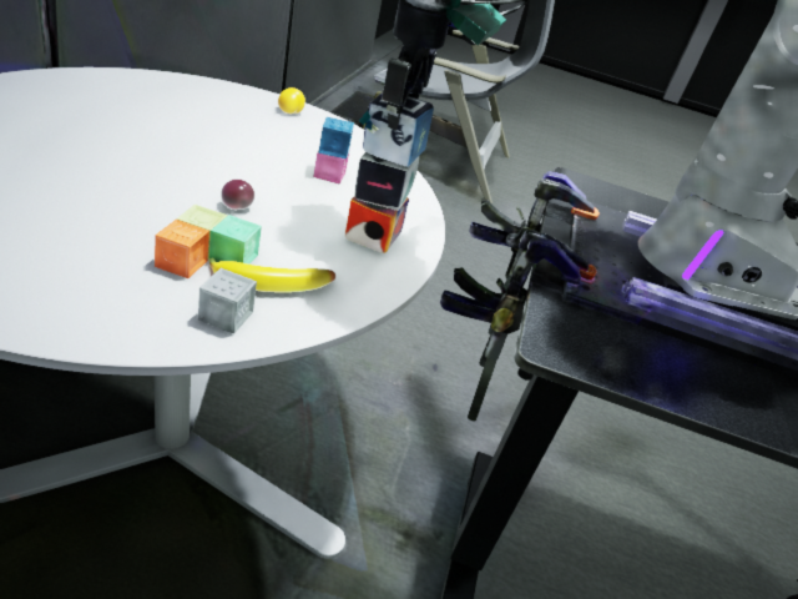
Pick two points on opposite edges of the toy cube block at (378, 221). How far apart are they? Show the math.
Real span ~ 9.7 cm
Endpoints: (348, 216), (402, 226)
Span in pixels = sqrt((402 - 348)**2 + (226 - 216)**2) = 55 px
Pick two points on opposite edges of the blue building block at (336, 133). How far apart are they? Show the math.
Real span ~ 7.2 cm
Endpoints: (332, 155), (340, 119)
Span in pixels = sqrt((340 - 332)**2 + (155 - 119)**2) = 37 px
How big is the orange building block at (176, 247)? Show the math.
Real span ~ 8.3 cm
Endpoints: (154, 240), (208, 257)
Span in pixels = sqrt((208 - 154)**2 + (257 - 240)**2) = 57 px
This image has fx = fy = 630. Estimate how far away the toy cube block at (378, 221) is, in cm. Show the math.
Distance = focal length * real span / span in pixels = 630 * 9.7 / 55 = 111.1 cm
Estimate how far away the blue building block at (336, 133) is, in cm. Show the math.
Distance = focal length * real span / span in pixels = 630 * 7.2 / 37 = 122.6 cm
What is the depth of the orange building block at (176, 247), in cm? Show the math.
Distance = focal length * real span / span in pixels = 630 * 8.3 / 57 = 91.7 cm
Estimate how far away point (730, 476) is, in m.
1.897
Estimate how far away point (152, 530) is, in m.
1.357
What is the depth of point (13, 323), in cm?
75.0
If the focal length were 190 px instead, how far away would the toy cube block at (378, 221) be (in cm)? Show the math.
Distance = focal length * real span / span in pixels = 190 * 9.7 / 55 = 33.5 cm
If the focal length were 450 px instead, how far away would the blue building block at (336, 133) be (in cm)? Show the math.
Distance = focal length * real span / span in pixels = 450 * 7.2 / 37 = 87.6 cm
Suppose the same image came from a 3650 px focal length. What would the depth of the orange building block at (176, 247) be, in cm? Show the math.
Distance = focal length * real span / span in pixels = 3650 * 8.3 / 57 = 531.5 cm
